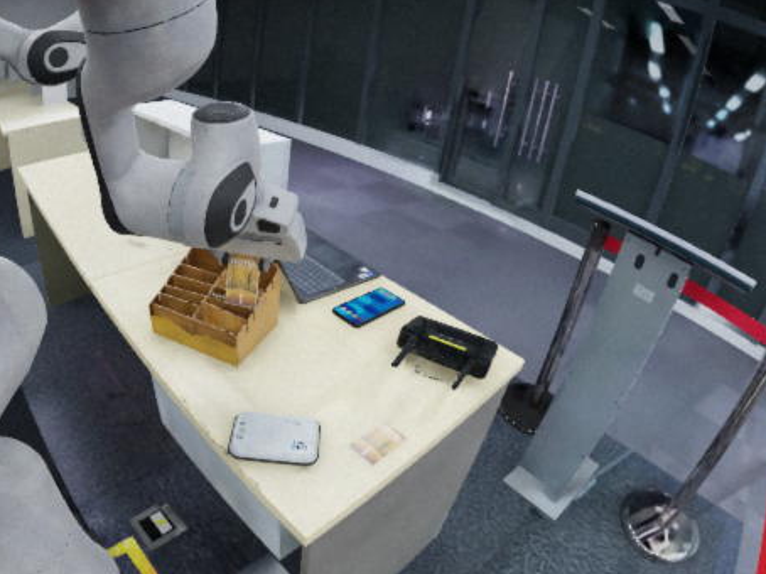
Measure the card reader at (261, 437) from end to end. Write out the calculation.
Actual span ≈ 13.1 cm
Opposite edges: (231, 434), (318, 443)
Span in pixels = sqrt((318 - 231)^2 + (443 - 434)^2) = 87 px
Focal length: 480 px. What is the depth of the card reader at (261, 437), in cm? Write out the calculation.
Distance = focal length * actual span / span in pixels = 480 * 13.1 / 87 = 72.3 cm
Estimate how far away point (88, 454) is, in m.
1.406
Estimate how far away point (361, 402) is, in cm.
80.1
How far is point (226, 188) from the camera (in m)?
0.486
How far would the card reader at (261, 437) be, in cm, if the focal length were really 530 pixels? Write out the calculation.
Distance = focal length * actual span / span in pixels = 530 * 13.1 / 87 = 79.8 cm
